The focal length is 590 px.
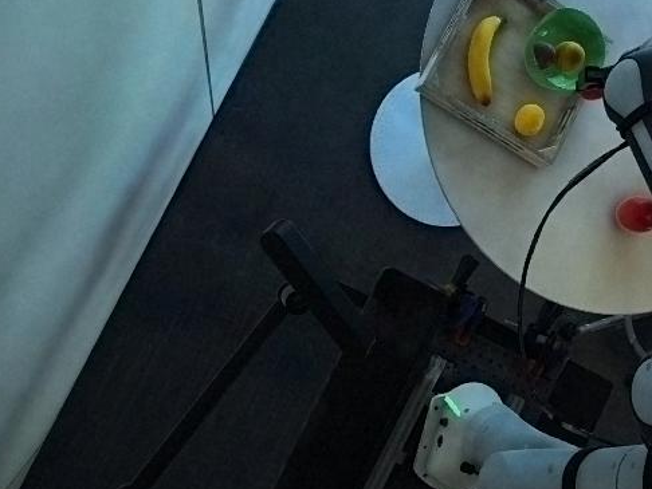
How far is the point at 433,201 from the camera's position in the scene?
2227 mm

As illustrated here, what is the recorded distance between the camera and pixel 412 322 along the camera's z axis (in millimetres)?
1205

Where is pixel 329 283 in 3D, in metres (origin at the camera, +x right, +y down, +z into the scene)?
(0.005, 0.041, 0.631)

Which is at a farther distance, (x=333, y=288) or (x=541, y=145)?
(x=541, y=145)

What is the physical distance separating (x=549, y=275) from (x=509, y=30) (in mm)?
497

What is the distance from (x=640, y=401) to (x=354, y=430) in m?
0.70

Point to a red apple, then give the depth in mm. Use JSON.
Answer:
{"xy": [633, 219], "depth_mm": 1127}

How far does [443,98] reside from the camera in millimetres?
1073

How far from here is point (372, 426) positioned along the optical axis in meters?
1.20

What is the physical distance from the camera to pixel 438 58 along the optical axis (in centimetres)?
105.9

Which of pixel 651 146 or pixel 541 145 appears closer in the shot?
pixel 651 146

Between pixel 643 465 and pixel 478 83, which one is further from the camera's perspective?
pixel 478 83

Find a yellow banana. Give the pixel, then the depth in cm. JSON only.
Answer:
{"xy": [482, 54], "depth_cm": 108.1}

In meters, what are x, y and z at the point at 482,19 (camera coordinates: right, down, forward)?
(0.305, -0.438, 1.120)

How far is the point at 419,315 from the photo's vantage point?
47.52 inches

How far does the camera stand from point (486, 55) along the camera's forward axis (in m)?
1.08

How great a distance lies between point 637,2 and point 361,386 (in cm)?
98.4

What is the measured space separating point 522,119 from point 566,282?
1.143 feet

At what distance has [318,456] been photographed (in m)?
1.19
